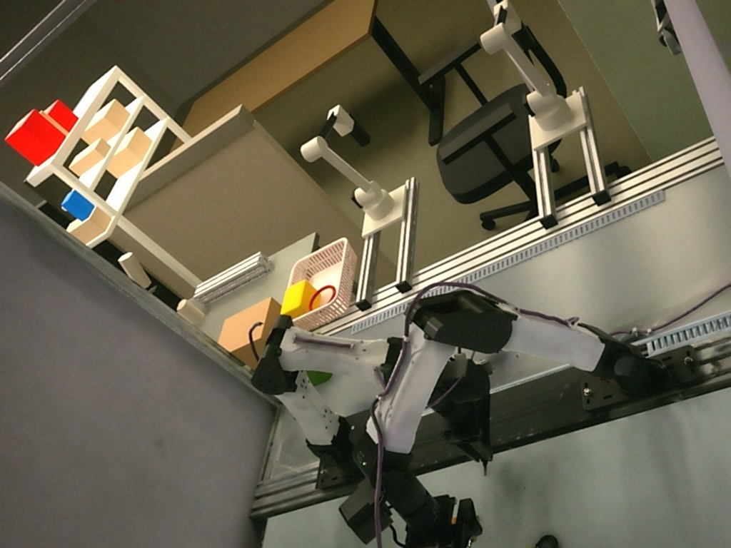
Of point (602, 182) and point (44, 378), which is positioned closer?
point (44, 378)

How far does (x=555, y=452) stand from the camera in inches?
49.68

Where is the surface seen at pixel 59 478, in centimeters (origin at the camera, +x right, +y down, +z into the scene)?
(-55.7, 37.2, 132.9)

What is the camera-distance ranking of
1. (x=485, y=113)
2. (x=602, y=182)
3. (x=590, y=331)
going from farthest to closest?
1. (x=485, y=113)
2. (x=602, y=182)
3. (x=590, y=331)

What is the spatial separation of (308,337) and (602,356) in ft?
1.551

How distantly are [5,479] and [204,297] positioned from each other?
1.320 m

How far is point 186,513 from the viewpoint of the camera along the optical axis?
1.526 meters

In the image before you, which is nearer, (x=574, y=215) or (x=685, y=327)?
(x=685, y=327)

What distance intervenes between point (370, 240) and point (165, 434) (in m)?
0.777

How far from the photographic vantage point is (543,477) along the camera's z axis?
1245 millimetres

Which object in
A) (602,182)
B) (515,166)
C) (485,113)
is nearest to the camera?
(602,182)

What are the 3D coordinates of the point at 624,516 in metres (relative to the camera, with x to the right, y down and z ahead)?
(0.394, 0.369, 1.112)

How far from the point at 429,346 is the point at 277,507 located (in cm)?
80.4

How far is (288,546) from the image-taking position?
5.014 feet

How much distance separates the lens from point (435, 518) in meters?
1.116

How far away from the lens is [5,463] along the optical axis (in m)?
1.259

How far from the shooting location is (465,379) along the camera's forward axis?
45.51 inches

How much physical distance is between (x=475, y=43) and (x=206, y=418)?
1730mm

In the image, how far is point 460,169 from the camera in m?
2.625

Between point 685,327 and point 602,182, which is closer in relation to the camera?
point 685,327

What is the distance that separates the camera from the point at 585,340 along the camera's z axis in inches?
44.25

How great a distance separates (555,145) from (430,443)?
133.3 centimetres

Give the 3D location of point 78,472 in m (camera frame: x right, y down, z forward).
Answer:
(-0.536, 0.370, 1.363)
